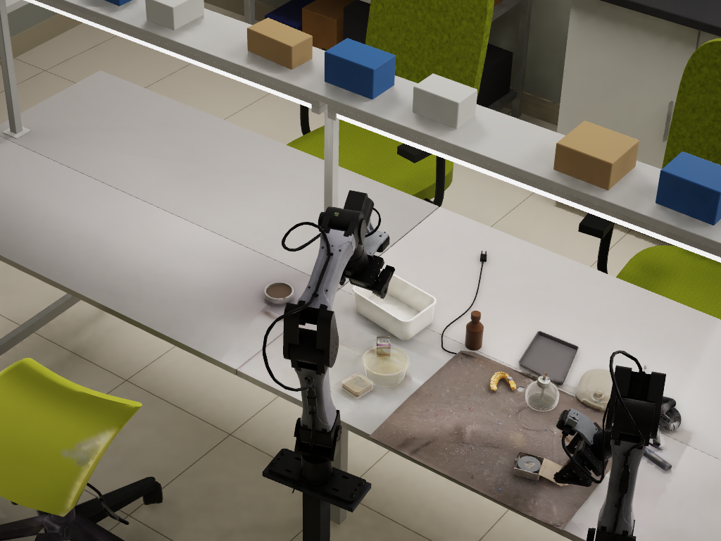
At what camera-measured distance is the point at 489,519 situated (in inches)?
159.15

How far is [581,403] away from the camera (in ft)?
10.663

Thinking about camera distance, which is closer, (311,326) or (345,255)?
(345,255)

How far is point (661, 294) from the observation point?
4.082m

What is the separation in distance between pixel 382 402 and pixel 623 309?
0.673m

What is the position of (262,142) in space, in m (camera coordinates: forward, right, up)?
(4.120, -0.270, 0.354)

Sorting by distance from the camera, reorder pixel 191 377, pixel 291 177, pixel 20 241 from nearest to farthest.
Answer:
1. pixel 20 241
2. pixel 291 177
3. pixel 191 377

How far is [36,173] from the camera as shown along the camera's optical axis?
3969 millimetres

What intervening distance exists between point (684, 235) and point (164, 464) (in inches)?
74.52

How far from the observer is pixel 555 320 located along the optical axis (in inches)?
137.60

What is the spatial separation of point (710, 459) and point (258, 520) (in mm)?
1381

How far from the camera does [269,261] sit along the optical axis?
12.025 feet

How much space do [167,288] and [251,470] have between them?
2.674 ft

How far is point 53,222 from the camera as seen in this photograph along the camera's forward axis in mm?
3783

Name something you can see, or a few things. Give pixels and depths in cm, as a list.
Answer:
- dark tray (559, 360): 337.0 cm
- brown bottle (471, 332): 336.8 cm
- glass alcohol lamp (547, 397): 321.1 cm

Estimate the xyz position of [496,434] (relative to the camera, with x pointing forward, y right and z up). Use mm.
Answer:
(3168, 288, -350)

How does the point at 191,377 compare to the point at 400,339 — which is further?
the point at 191,377

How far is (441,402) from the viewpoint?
3249 millimetres
